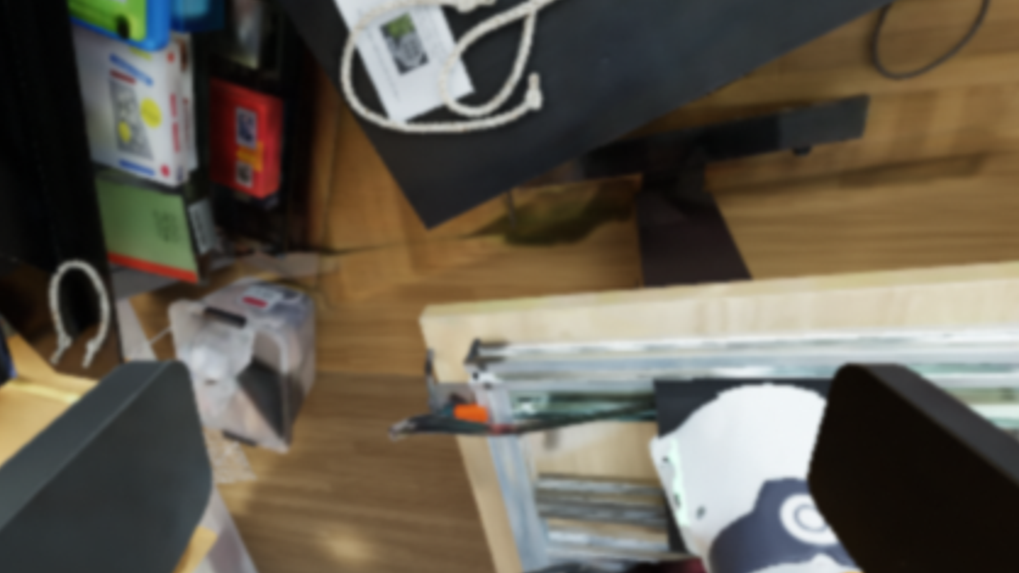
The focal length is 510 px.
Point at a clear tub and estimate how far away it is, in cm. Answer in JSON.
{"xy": [235, 405], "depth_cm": 161.7}
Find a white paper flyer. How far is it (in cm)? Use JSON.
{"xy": [420, 30], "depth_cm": 66.5}
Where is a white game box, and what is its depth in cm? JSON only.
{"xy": [186, 47], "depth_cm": 91.4}
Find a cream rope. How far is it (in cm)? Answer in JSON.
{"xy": [539, 1], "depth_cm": 60.0}
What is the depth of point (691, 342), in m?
0.462
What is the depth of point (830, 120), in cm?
93.4
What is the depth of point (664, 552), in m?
0.596
